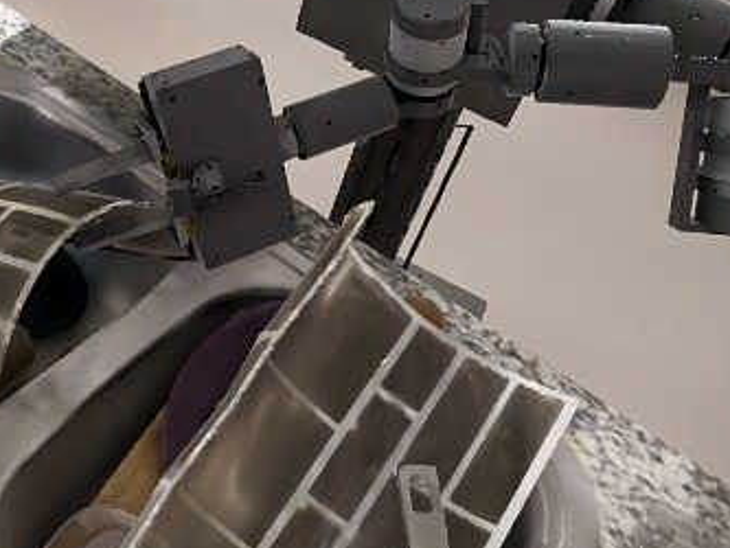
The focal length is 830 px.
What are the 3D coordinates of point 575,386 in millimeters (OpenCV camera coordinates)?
(199, 105, 826)

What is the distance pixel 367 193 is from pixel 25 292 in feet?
3.129

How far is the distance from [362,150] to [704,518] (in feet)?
2.657

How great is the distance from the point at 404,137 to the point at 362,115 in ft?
2.301

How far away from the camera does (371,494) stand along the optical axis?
2.315 feet

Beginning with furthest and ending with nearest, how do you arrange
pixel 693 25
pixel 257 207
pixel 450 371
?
pixel 693 25 > pixel 450 371 > pixel 257 207

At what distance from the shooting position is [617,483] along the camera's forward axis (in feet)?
2.497

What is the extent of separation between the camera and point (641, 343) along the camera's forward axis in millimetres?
2295

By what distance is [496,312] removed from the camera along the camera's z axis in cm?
221.0

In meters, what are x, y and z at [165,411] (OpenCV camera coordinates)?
(-0.173, 0.117, 0.719)

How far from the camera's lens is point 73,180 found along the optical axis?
0.587 m

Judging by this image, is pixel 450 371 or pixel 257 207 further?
pixel 450 371

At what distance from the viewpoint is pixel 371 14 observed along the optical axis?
0.961 meters

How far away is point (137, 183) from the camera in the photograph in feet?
2.808

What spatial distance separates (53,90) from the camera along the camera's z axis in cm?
89.4

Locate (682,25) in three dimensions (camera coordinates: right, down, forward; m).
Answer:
(0.334, -0.265, 0.894)

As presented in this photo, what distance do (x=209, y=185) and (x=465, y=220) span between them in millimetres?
1860

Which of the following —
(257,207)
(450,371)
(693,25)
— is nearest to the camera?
(257,207)

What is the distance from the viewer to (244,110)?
0.613 meters

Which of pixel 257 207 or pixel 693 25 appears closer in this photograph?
pixel 257 207

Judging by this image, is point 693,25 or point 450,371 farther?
point 693,25

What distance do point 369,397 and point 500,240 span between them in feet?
5.730

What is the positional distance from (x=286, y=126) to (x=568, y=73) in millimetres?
222
